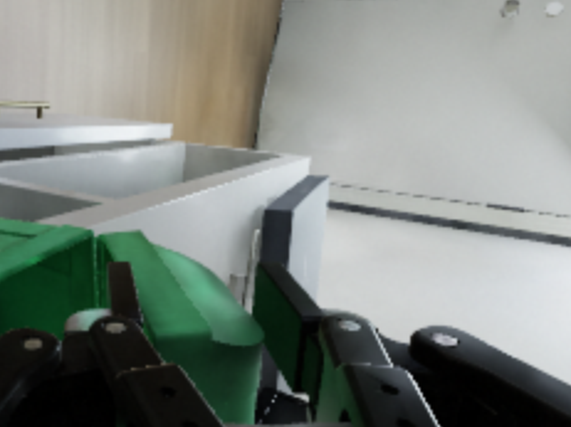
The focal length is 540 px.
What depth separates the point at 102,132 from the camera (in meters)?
0.714

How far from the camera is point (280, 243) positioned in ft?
2.149

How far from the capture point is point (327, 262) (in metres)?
1.886

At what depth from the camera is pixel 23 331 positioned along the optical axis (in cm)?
10.7

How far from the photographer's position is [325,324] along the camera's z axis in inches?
5.26

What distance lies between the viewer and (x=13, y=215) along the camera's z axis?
15.61 inches

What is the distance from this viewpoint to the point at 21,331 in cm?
10.6

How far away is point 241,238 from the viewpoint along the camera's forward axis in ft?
2.026
